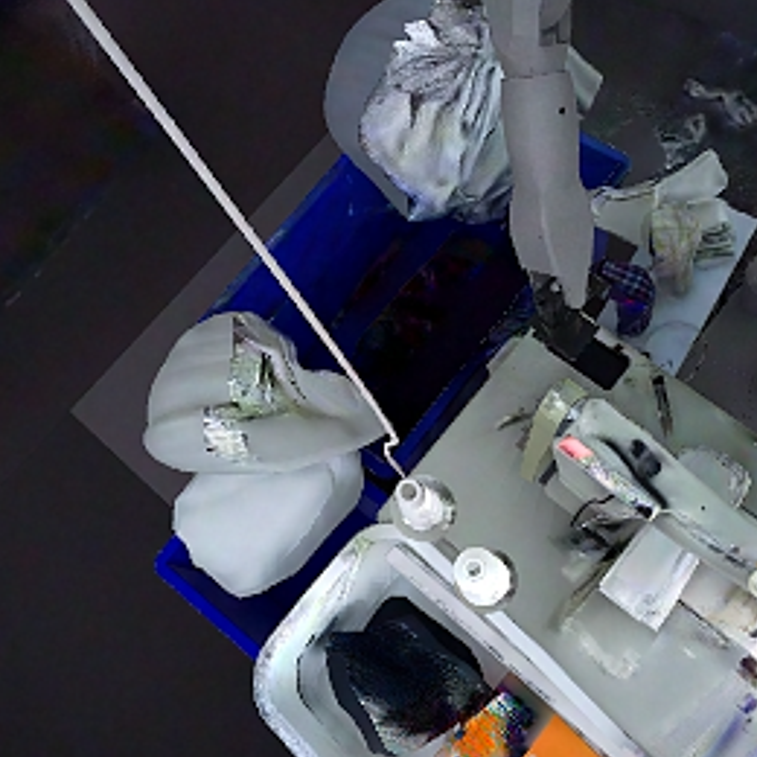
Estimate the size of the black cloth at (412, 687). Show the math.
Physical span ≈ 22.2 cm
Edges: (369, 620), (442, 734)
Span in the image = √((442 − 369)² + (734 − 620)²) = 135 px
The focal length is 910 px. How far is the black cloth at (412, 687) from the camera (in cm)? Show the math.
Distance from the camera = focal length × physical span ÷ span in the image = 910 × 22.2 ÷ 135 = 149.6 cm
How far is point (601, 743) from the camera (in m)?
1.33
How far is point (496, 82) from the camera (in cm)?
195.5
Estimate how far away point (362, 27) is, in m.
2.06
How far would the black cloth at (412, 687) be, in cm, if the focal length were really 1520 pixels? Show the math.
Distance from the camera = focal length × physical span ÷ span in the image = 1520 × 22.2 ÷ 135 = 250.0 cm
